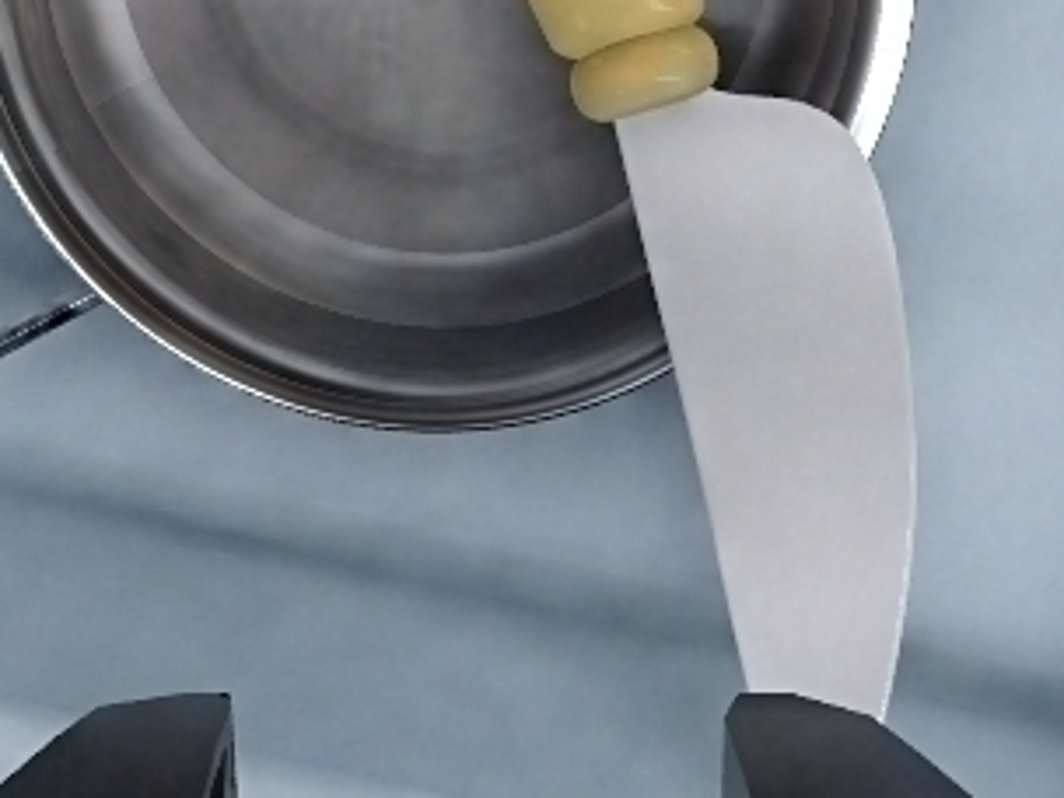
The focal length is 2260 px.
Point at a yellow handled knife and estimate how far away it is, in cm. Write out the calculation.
Position in the image: (778, 386)
Edge pixels: (637, 217), (856, 141)
Apparent size = √((856 − 637)² + (217 − 141)²) = 232 px
Actual size ≈ 2.5 cm
Distance = focal length × actual size / apparent size = 2260 × 2.5 / 232 = 24.4 cm
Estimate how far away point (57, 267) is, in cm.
27.7
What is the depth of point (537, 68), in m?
0.27
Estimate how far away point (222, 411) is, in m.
0.28
